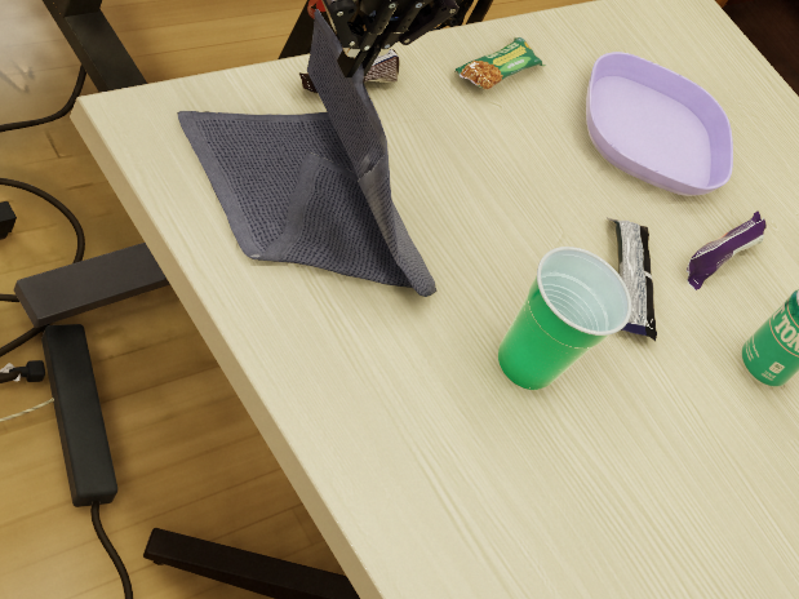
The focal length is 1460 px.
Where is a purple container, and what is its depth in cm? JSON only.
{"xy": [626, 131], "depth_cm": 162.9}
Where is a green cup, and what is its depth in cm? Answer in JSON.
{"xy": [575, 298], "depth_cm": 131.9}
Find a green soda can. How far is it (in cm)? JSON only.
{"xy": [775, 364], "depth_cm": 143.0}
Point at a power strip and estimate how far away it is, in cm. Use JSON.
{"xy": [67, 378], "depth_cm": 189.4}
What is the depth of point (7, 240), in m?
2.040
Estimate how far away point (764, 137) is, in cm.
175.0
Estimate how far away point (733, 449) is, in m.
1.380
